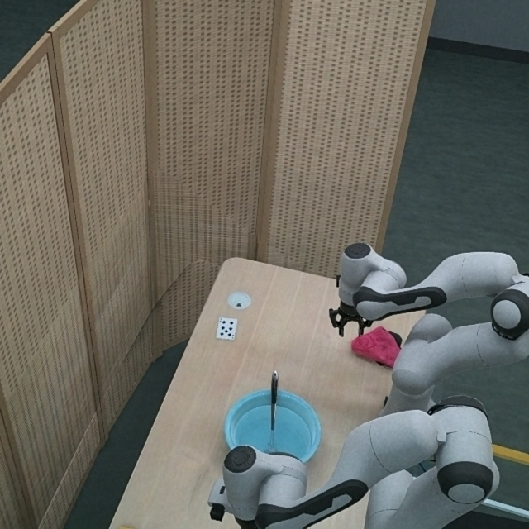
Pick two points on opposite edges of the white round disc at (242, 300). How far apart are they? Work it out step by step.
True span ≈ 7.6 cm
Edges: (228, 300), (251, 300)
Apparent span = 251 - 228 = 23 px
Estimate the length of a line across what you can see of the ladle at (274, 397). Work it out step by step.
True span ≈ 14.5 cm
Edges: (274, 371), (274, 422)
Apparent span = 422 - 371 = 51 px
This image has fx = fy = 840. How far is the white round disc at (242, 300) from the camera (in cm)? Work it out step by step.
Distance = focal length × true span / apparent span = 840 × 7.6 / 23 = 277.6 cm
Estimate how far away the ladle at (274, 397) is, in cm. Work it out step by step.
Distance = focal length × true span / apparent span = 840 × 14.5 / 51 = 238.8 cm
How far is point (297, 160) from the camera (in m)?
3.165
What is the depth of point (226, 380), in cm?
254.7
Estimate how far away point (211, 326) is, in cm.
269.5
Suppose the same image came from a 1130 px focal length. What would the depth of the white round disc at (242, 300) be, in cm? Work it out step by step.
Distance = focal length × true span / apparent span = 1130 × 7.6 / 23 = 373.4 cm
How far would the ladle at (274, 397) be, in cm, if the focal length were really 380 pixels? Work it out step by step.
Distance = focal length × true span / apparent span = 380 × 14.5 / 51 = 108.0 cm
